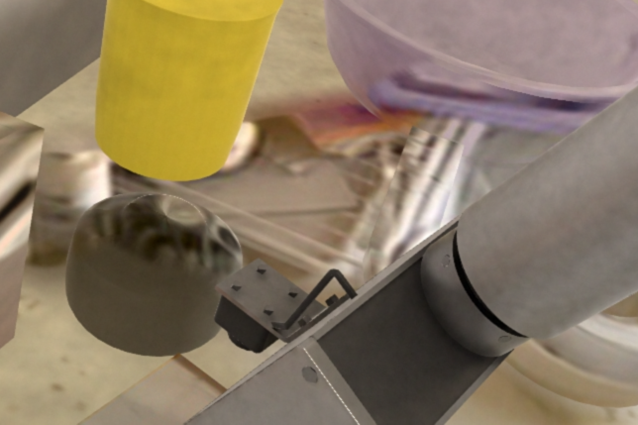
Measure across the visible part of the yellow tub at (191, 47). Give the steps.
Actual size ≈ 9.7 cm
Opposite edges: (101, 53), (258, 69)
Size in pixels = √((258 - 101)² + (69 - 53)²) = 158 px
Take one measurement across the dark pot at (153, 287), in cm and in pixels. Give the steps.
Actual size ≈ 8.3 cm
Opposite edges: (124, 351), (175, 196)
Size in pixels = √((175 - 124)² + (351 - 196)²) = 163 px
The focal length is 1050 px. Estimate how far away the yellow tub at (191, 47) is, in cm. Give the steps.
Distance = focal length · actual size / size in pixels = 1050 · 9.7 / 158 = 64.5 cm
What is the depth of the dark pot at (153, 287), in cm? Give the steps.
Distance = focal length · actual size / size in pixels = 1050 · 8.3 / 163 = 53.5 cm
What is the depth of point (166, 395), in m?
0.474
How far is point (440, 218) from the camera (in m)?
0.669
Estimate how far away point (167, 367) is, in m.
0.489
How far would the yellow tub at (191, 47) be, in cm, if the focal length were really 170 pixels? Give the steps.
Distance = focal length · actual size / size in pixels = 170 · 9.7 / 158 = 10.4 cm
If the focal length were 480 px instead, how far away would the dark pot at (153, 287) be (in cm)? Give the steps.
Distance = focal length · actual size / size in pixels = 480 · 8.3 / 163 = 24.4 cm
